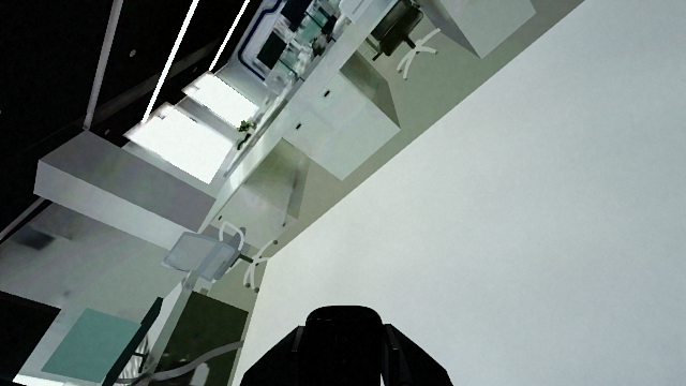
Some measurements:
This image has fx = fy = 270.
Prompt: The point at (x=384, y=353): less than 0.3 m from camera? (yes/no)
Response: yes

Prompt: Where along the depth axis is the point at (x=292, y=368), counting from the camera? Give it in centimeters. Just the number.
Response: 11.8

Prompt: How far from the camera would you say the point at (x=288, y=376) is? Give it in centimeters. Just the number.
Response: 11.5

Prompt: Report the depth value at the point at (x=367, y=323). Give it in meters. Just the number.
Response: 0.124

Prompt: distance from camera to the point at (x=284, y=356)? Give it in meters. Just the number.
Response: 0.110

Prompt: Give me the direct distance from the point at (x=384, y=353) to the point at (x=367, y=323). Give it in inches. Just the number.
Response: 0.7

